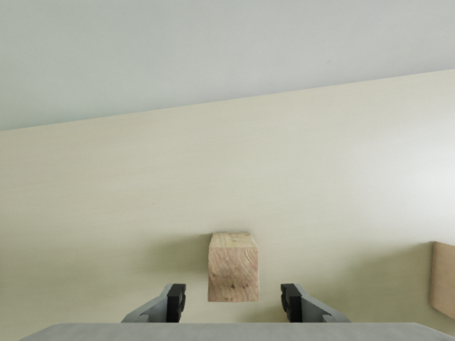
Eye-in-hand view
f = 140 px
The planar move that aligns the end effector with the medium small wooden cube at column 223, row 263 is 9 mm left and 12 mm up.
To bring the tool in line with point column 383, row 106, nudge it right.
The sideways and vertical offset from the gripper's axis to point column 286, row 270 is 72 mm right and 20 mm down.
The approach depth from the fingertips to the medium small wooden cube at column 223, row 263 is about 21 mm.
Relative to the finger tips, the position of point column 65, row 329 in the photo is lower.
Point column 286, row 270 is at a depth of 188 mm.
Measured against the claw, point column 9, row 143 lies left.
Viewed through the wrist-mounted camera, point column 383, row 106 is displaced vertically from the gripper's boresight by 209 mm up.
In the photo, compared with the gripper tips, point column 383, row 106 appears higher.
